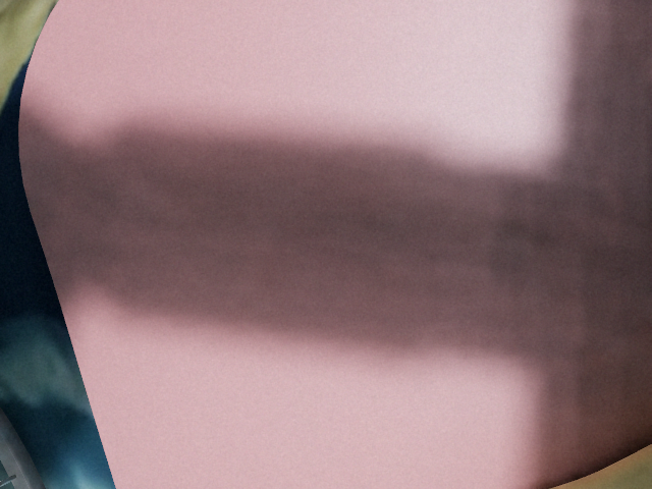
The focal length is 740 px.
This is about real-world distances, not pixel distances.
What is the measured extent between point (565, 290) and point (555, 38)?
0.054 meters

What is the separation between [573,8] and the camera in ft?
0.515

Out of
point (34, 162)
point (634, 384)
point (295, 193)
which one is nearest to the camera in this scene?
point (634, 384)

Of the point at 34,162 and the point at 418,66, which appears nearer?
the point at 418,66

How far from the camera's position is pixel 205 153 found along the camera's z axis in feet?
0.619

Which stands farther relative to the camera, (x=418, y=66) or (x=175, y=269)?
(x=175, y=269)

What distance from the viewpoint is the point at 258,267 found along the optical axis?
0.186 metres

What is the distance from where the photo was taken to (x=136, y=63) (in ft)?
0.635

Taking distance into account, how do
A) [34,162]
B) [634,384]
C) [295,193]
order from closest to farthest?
[634,384] < [295,193] < [34,162]

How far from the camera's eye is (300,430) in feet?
0.607

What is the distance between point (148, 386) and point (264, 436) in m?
0.035

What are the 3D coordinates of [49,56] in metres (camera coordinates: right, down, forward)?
(-0.075, -0.051, 0.203)

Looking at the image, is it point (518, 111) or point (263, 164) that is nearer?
point (518, 111)

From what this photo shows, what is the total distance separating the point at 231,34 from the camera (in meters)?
0.184

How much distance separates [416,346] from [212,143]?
0.235 feet

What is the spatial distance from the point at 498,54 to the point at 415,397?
80 mm

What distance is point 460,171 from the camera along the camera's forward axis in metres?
0.167

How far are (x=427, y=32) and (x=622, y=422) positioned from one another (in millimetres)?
96

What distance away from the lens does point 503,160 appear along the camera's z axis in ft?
0.538

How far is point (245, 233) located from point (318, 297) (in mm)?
25

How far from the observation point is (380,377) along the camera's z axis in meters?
0.177

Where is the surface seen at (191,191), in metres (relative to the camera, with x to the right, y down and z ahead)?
(-0.035, -0.014, 0.191)

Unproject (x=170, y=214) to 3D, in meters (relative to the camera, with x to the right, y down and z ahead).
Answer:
(-0.040, -0.008, 0.193)
